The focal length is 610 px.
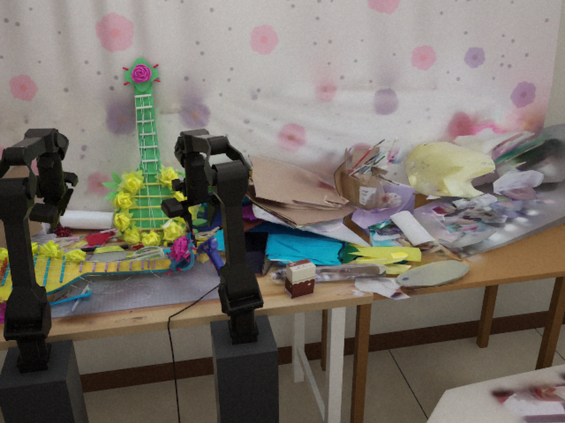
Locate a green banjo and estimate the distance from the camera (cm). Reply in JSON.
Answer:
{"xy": [140, 191], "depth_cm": 181.1}

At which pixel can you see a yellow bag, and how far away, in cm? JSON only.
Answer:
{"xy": [451, 168], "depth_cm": 196.6}

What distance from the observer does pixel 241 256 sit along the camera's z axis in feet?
4.425

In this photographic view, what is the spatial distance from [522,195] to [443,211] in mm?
259

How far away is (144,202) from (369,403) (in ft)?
3.681

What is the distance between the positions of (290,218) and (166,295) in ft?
1.286

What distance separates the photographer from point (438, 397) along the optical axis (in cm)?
226.5

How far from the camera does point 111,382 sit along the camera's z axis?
7.559ft

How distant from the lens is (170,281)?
1.630m

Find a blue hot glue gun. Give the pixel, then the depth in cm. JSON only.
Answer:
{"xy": [214, 256], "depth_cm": 165.1}

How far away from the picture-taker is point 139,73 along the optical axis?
175.8cm

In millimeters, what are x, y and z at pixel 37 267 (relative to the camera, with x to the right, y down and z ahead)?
(-641, 147, 1596)

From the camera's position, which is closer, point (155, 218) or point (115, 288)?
point (115, 288)

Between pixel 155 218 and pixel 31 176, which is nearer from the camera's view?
pixel 31 176

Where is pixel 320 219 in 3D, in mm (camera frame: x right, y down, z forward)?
(107, 24, 1738)

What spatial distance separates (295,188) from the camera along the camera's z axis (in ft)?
6.076

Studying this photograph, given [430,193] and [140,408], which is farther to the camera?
[140,408]

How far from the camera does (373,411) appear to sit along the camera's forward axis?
7.230ft

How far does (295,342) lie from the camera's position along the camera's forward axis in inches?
88.78

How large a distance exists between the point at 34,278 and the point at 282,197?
2.363ft
